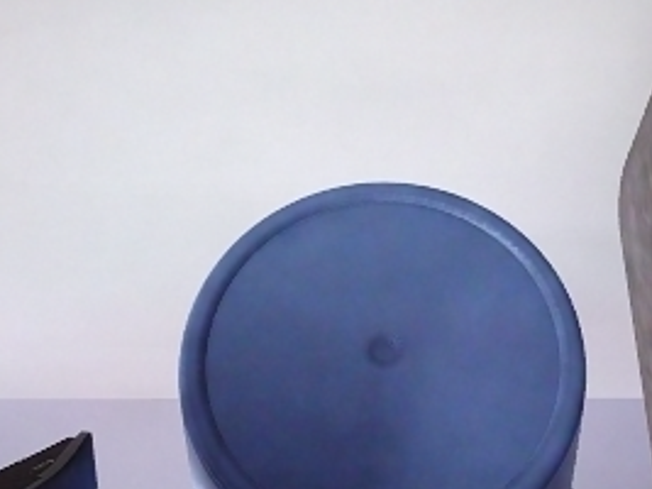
Q: I'm checking: the blue cup at pixel (x=313, y=343) further than 20 centimeters from the camera?
A: no
Q: Measured from the camera, is the spot at (x=565, y=448) farther than the spot at (x=597, y=316)?
A: no
Q: Determine whether the spot at (x=396, y=321) is located at a distance greater than 20 centimeters from the camera.
A: no
